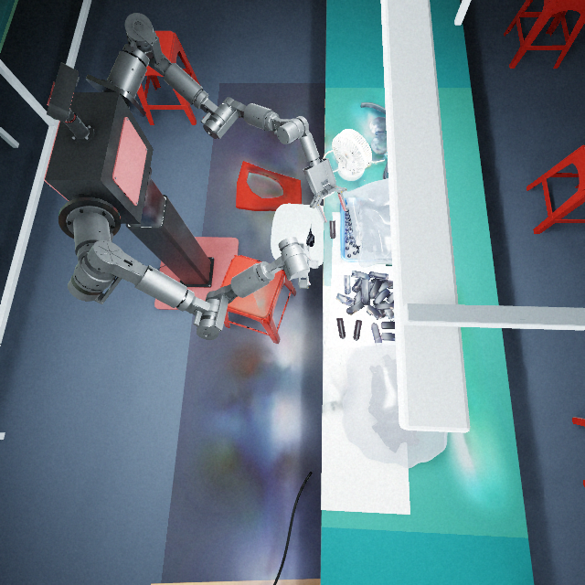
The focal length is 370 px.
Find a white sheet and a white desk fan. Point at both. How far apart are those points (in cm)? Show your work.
White sheet: pixel (335, 312), depth: about 140.9 cm
White desk fan: pixel (353, 169), depth: about 147.8 cm
Offset across the image: about 57.4 cm
Depth offset = 147.8 - 140.9 = 6.9 cm
Total distance = sqrt(offset across the image^2 + depth offset^2) = sqrt(57.4^2 + 6.9^2) = 57.8 cm
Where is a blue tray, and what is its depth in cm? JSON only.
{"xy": [342, 245], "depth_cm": 146.2}
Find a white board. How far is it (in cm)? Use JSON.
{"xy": [348, 480], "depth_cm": 124.2}
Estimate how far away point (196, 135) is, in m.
2.568
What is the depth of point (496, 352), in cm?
134.7
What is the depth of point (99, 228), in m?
1.056
